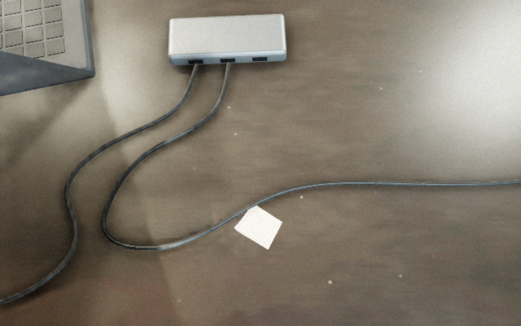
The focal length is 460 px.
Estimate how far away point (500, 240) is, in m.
0.378
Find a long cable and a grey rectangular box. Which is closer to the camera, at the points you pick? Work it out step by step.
Long cable: pixel (74, 223), depth ≈ 38.4 cm
Grey rectangular box: pixel (241, 38), depth ≈ 43.1 cm
Depths: 38.4 < 43.1
Closer to the camera: long cable
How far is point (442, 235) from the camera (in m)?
0.380
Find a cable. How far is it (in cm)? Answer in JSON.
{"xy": [418, 183], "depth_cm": 39.1}
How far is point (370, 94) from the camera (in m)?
0.427
